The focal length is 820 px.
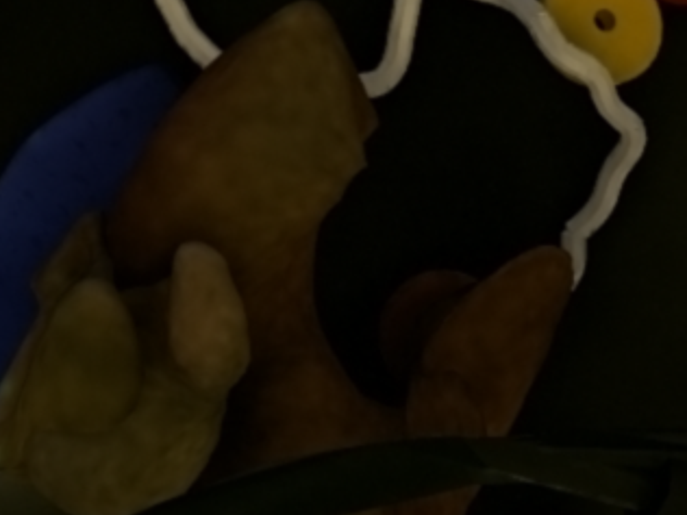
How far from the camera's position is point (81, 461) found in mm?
155

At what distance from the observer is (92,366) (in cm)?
15.0

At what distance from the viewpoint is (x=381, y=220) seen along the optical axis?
22.4 centimetres

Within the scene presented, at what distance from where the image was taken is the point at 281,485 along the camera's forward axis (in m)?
0.065

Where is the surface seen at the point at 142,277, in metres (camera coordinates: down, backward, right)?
(0.004, -0.158, -0.040)

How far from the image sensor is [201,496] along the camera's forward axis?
0.062 m

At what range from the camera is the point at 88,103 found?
206mm

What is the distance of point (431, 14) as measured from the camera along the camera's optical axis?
0.220 m

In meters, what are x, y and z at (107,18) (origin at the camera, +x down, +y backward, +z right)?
(-0.068, -0.218, -0.065)

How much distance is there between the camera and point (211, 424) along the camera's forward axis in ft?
0.502

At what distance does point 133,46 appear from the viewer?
0.717 ft

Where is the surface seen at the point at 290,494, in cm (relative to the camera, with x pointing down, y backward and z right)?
(2.0, -6.6, -0.4)
